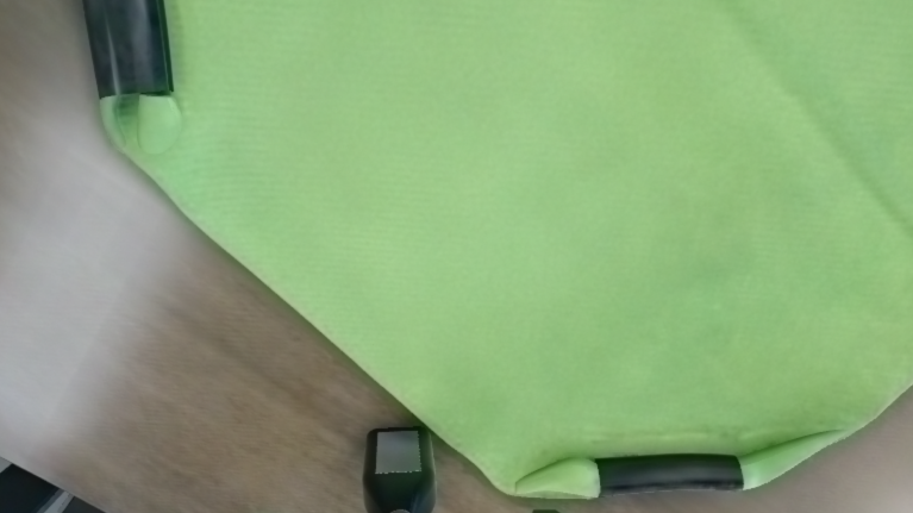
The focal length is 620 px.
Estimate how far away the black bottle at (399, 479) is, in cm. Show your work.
True size ≈ 2.1 cm
Opposite edges: (361, 482), (435, 478)
Size in pixels = √((435 − 361)² + (482 − 478)²) = 74 px
Distance = focal length × true size / size in pixels = 620 × 2.1 / 74 = 17.6 cm
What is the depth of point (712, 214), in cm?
18.8
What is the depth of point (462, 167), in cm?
18.2
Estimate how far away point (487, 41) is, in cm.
17.2
